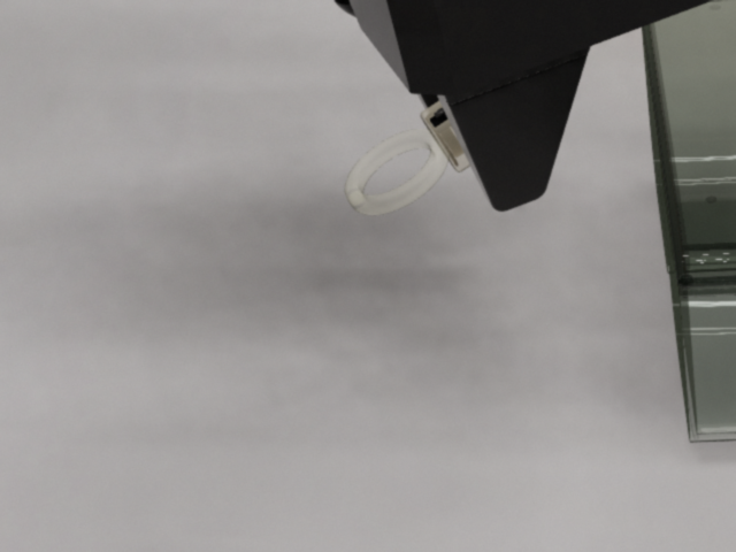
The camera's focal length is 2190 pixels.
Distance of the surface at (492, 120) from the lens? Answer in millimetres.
412 millimetres.
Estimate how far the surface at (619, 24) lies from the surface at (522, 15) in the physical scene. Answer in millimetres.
16 millimetres.
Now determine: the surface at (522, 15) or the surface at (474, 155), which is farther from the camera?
The surface at (474, 155).
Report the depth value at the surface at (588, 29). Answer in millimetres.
325 millimetres.
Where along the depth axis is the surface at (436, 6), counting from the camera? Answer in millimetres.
316 millimetres.
